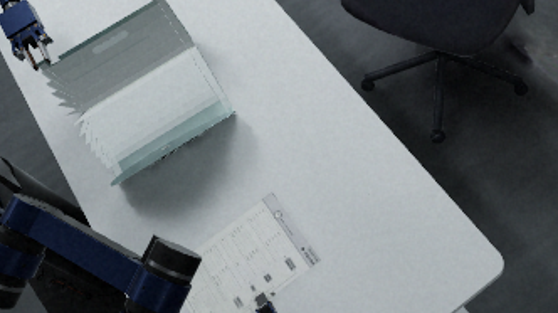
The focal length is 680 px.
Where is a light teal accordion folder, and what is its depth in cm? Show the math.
Location: (153, 106)
Opposite edges: (101, 31), (173, 152)
Apparent size = √((173 − 101)² + (152 − 31)²) = 141 px
True size ≈ 33.5 cm
Depth = focal length × true size / apparent size = 680 × 33.5 / 141 = 161.6 cm
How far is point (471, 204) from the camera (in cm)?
231.6
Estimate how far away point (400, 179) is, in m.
1.553
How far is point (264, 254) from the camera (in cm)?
152.3
